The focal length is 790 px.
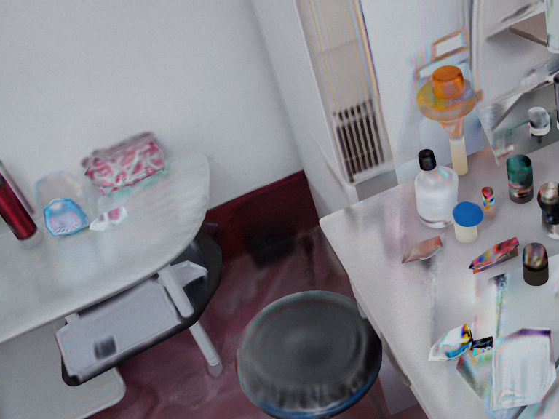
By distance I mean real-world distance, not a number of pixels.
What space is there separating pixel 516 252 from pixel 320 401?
20.09 inches

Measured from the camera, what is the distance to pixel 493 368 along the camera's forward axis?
1.241 m

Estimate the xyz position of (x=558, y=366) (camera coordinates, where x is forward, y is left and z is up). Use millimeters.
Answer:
(1242, -438, -247)

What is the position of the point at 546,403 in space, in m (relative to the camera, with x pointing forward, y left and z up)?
(1.208, -0.409, -0.296)

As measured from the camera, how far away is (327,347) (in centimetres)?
172.9

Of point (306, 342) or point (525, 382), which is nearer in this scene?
point (525, 382)

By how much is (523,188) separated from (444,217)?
0.519 ft

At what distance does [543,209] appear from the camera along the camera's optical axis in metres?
1.413

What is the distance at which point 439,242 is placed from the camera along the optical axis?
1488mm

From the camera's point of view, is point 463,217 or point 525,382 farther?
point 463,217

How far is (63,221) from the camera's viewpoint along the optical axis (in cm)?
204.7

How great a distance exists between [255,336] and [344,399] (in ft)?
0.886

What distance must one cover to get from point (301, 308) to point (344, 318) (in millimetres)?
108

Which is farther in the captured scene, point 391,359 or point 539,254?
point 391,359

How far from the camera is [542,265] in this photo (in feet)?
4.419

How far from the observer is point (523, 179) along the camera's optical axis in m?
1.489

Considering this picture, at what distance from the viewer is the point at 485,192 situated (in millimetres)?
1483
